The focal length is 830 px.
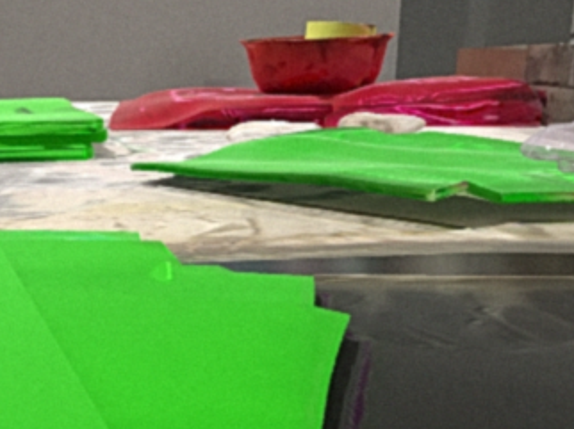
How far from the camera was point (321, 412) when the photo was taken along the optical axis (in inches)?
9.83

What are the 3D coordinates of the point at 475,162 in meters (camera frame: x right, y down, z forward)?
(0.129, -0.035, 0.618)

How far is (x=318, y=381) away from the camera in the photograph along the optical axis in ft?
0.88

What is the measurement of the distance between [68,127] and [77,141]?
0.03 metres

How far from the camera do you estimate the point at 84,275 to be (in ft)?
1.19

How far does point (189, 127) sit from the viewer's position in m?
1.04

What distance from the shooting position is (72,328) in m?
0.30

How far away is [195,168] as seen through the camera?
598 mm

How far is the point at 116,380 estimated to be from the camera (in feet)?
0.86

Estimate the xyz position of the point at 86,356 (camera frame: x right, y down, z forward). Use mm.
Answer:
(-69, 49, 277)

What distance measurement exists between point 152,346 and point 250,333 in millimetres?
37

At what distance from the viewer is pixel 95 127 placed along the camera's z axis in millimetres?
793

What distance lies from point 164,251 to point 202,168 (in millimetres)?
207

